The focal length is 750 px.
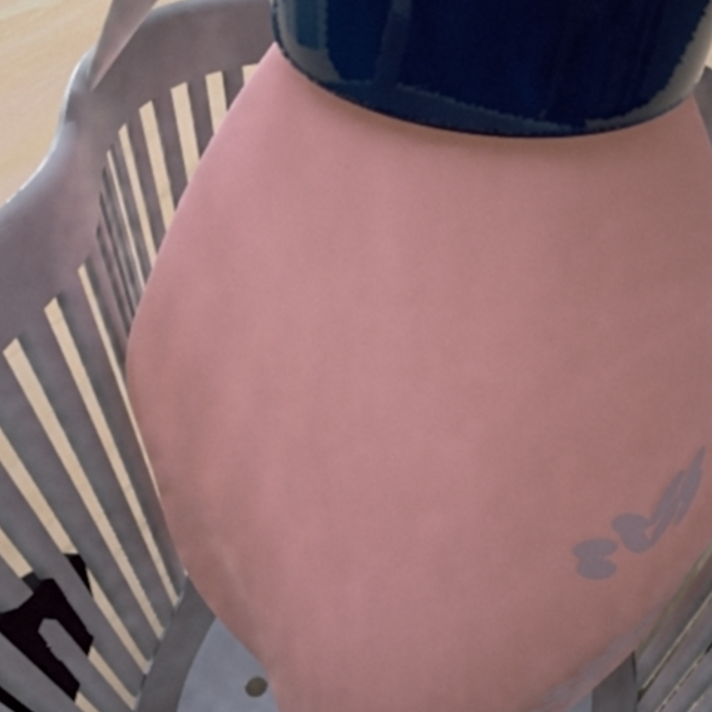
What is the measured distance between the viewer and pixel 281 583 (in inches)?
2.85

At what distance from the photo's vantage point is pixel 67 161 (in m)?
0.088

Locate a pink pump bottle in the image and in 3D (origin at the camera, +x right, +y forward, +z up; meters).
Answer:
(480, 170), at (0.009, 0.055, 0.014)

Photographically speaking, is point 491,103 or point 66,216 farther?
point 66,216

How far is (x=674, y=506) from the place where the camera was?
0.074 m

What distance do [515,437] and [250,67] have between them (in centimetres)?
31.9

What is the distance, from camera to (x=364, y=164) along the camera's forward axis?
5.7 cm

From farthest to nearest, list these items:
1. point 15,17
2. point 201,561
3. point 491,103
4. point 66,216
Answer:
1. point 15,17
2. point 201,561
3. point 66,216
4. point 491,103

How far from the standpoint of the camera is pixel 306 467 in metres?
0.066

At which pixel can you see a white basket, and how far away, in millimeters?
[70,214], 89 millimeters

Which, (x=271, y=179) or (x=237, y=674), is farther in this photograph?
(x=237, y=674)

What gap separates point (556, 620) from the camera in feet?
0.235

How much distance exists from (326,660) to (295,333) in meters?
0.031

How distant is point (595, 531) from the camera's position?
0.069m

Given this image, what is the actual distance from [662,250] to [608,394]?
0.013 meters

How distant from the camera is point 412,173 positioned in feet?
0.183

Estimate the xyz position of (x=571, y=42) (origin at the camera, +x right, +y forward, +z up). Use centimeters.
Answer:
(1.4, 4.8, 2.0)

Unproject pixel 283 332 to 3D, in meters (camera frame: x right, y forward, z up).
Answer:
(-0.006, 0.065, 0.002)

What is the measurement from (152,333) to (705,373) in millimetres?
59
